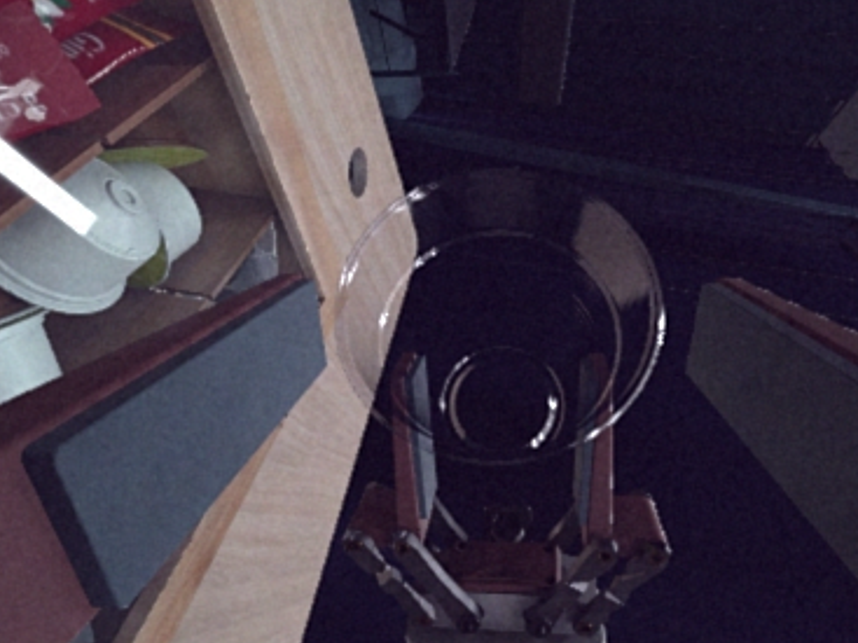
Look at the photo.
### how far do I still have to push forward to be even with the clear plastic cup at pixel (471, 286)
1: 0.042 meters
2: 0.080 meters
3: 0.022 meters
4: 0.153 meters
1

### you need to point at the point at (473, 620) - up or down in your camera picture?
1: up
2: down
2

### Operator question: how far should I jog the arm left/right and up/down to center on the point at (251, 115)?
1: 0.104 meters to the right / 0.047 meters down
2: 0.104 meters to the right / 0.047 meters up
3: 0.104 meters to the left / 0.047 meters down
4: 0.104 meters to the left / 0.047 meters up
4

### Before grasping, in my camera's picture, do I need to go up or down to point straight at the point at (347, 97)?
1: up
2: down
1

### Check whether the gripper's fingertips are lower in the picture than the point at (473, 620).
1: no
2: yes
1

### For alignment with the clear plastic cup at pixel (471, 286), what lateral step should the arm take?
0.011 meters to the left

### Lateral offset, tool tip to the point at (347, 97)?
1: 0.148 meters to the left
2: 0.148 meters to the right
1

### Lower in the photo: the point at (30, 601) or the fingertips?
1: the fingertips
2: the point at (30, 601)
2

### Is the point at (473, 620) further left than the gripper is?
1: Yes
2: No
1

